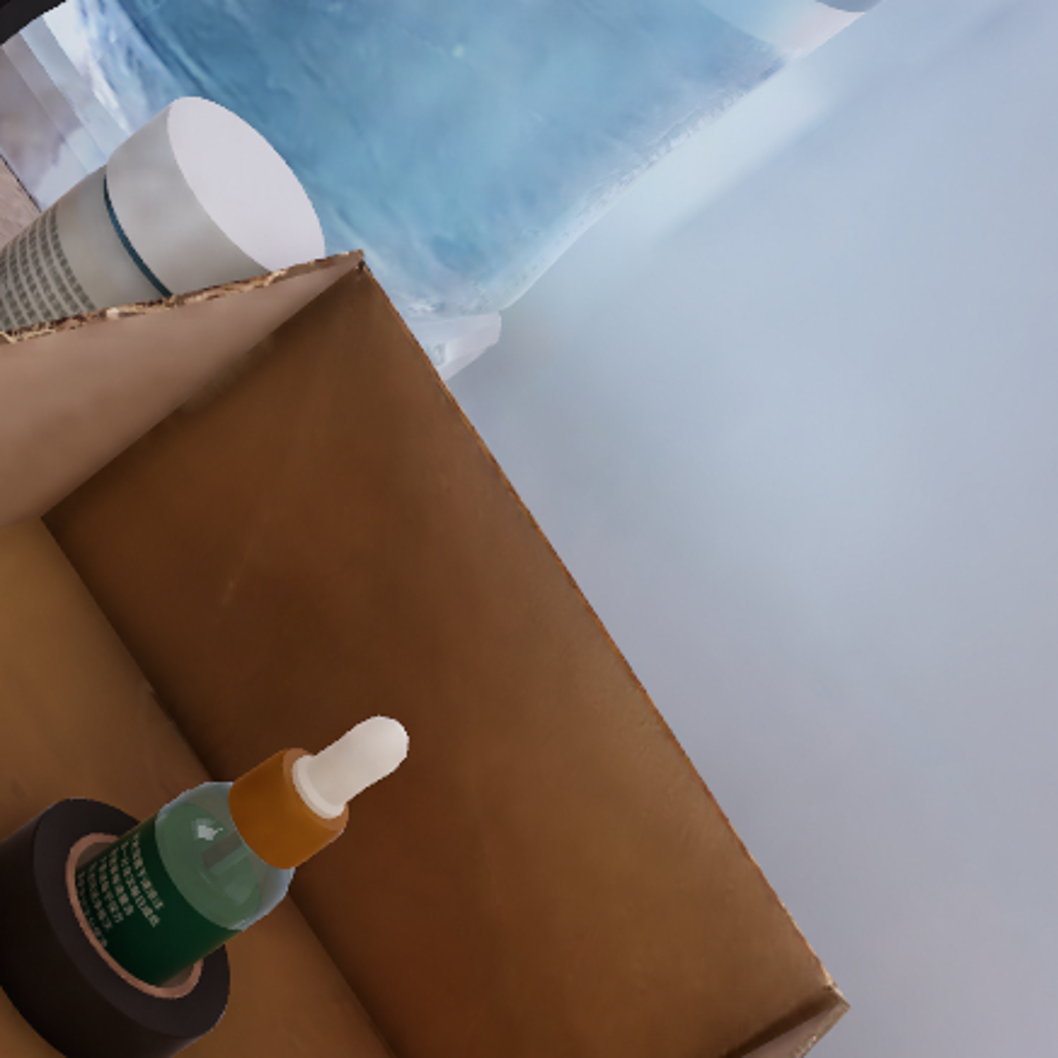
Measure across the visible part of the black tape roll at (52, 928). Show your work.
Actual size ≈ 5.8 cm
Opposite edges: (17, 828), (173, 1055)
Apparent size = √((173 − 17)² + (1055 − 828)²) = 275 px
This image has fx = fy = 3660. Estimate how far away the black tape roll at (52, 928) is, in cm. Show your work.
Depth = focal length × actual size / apparent size = 3660 × 5.8 / 275 = 77.2 cm
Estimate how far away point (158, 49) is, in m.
1.235
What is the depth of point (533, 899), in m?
0.849
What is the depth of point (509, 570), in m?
0.833
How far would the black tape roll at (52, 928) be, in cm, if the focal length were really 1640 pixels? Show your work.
Depth = focal length × actual size / apparent size = 1640 × 5.8 / 275 = 34.6 cm
